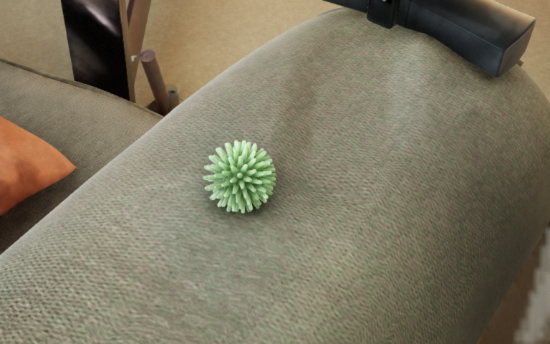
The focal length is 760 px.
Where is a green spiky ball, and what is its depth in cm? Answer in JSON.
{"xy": [239, 172], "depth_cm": 41.0}
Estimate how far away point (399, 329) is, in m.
0.42
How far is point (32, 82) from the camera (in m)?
0.92
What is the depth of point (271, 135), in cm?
46.8
